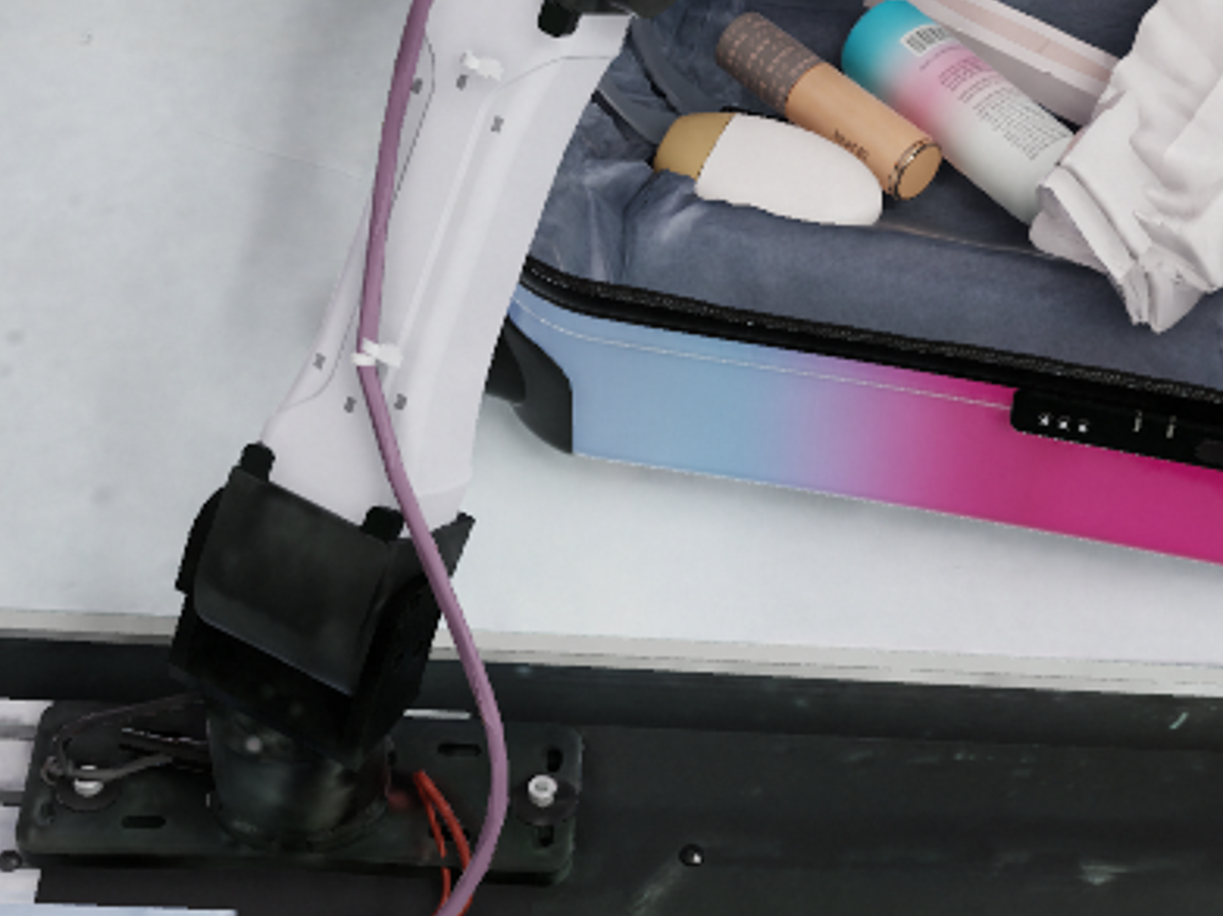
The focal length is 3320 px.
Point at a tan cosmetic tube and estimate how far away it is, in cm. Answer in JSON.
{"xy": [839, 98], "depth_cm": 148.1}
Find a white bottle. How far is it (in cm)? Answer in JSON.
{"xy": [749, 164], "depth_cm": 145.2}
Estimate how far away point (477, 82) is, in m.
1.112
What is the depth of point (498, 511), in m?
1.354
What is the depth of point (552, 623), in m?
1.317
